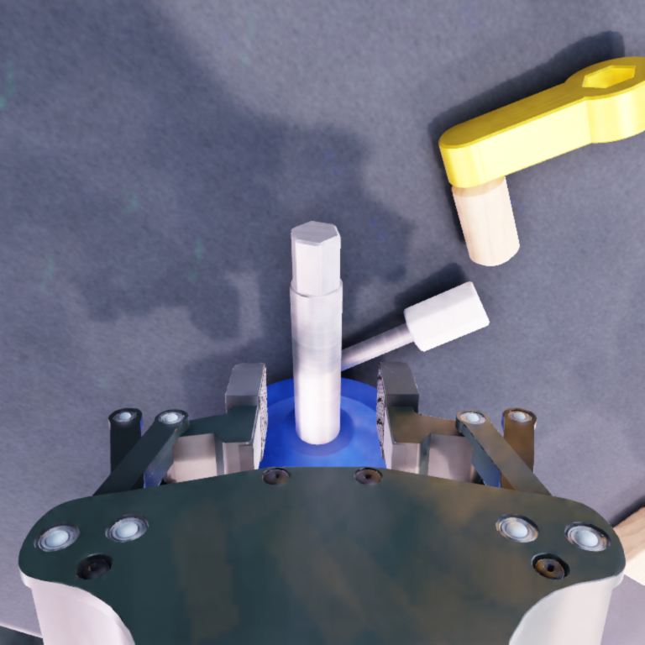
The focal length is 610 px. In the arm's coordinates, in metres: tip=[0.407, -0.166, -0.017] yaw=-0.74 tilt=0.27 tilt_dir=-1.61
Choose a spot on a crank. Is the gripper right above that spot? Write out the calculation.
Crank: at (518, 126)
Going straight down, the gripper lands at: (317, 382)
Error right in the image ≈ 0.051 m
Error up in the image ≈ 0.063 m
Image right, in the arm's axes = (cos(yaw), sin(yaw)) = (cos(-0.74), sin(-0.74)) = (0.738, -0.674)
Image up, in the arm's axes = (-sin(yaw), cos(yaw)) = (0.674, 0.738)
Move = error right · image right + error up · image up = 0.051 · (0.738, -0.674) + 0.063 · (0.674, 0.738) = (0.080, 0.012) m
New position = tip + move = (0.407, -0.166) + (0.080, 0.012) = (0.487, -0.154) m
Length of the move = √(0.080² + 0.012²) = 0.081 m
Lined up (within 0.02 m)? 0.081 ≥ 0.02, so no
